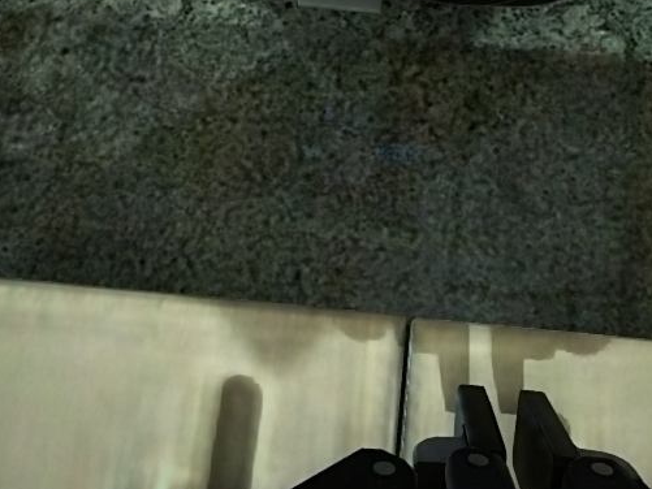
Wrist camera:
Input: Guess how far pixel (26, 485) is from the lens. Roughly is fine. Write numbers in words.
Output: Eighteen centimetres.
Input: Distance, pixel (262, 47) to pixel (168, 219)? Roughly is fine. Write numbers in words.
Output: Seventeen centimetres.
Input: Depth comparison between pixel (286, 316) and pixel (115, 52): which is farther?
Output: Pixel (115, 52).
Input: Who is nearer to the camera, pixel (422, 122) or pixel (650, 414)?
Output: Pixel (650, 414).
